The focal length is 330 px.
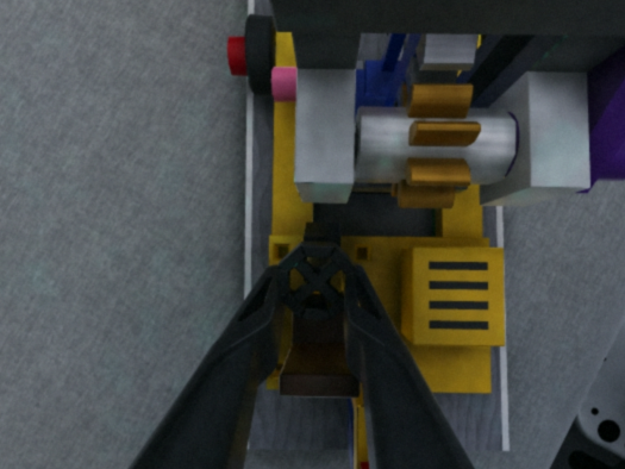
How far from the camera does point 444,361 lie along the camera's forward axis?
0.372 ft

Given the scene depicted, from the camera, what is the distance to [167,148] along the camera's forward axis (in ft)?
0.538

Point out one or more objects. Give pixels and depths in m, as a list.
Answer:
- pinion (424, 160): 0.057 m

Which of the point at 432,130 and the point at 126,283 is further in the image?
the point at 126,283

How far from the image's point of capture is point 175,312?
160 mm

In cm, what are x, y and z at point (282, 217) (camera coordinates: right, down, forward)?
(-1.1, -0.6, 12.4)

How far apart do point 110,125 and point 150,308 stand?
0.299 ft

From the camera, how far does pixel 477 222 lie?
121 mm

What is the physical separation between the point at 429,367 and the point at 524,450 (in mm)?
117

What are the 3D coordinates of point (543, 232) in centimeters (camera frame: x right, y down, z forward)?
(11.8, -0.1, 16.6)

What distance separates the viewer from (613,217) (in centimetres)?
17.2

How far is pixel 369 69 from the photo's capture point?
10.5cm

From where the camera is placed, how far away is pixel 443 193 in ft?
0.200

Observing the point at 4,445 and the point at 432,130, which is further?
the point at 4,445

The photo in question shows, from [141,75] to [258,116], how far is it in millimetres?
65

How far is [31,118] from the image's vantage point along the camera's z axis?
0.557 feet

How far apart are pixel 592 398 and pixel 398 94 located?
18.71 inches

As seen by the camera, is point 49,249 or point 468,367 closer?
point 468,367
